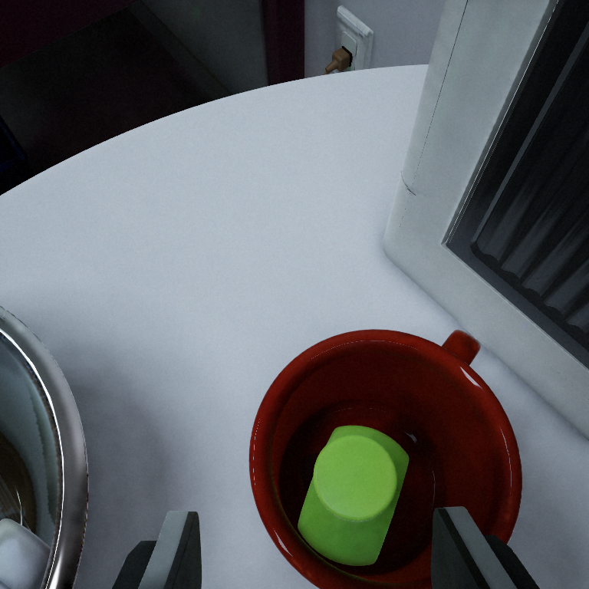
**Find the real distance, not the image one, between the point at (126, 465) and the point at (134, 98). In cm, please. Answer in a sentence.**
The segment joining the point at (126, 465) and the point at (134, 98) has a length of 132.4cm.

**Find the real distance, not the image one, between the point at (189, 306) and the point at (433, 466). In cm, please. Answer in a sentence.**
The segment joining the point at (189, 306) and the point at (433, 466) has a length of 15.2cm.

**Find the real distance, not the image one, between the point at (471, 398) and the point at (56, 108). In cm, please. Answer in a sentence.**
The segment joining the point at (471, 398) and the point at (56, 108) has a length of 146.6cm.

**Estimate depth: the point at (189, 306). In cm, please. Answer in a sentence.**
In camera coordinates, the point at (189, 306) has a depth of 29.5cm.

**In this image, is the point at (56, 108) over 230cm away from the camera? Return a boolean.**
false

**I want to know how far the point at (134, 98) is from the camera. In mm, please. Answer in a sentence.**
The range from the camera to the point at (134, 98) is 1390mm.

